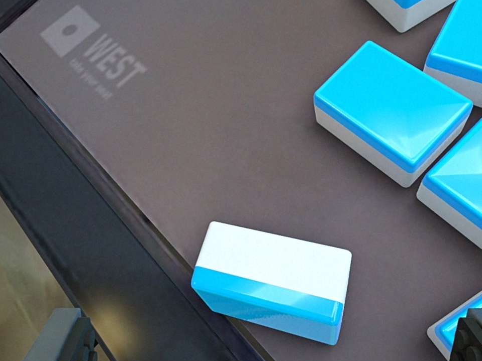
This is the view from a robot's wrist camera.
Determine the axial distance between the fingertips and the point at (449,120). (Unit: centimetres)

9.0 cm

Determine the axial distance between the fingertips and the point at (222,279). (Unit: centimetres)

5.6 cm

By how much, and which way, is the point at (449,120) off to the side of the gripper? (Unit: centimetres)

right by 7.6 cm

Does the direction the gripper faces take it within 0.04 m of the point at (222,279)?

yes

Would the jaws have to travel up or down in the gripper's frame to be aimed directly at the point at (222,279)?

down

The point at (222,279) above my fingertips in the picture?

yes

